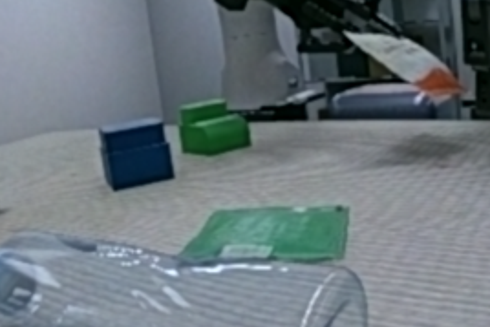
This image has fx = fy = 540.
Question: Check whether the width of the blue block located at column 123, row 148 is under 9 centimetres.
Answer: yes

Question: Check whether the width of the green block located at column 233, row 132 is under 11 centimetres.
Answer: yes

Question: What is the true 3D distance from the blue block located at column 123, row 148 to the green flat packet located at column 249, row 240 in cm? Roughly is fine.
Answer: 23 centimetres

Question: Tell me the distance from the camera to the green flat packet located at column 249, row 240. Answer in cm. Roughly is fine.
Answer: 32 centimetres

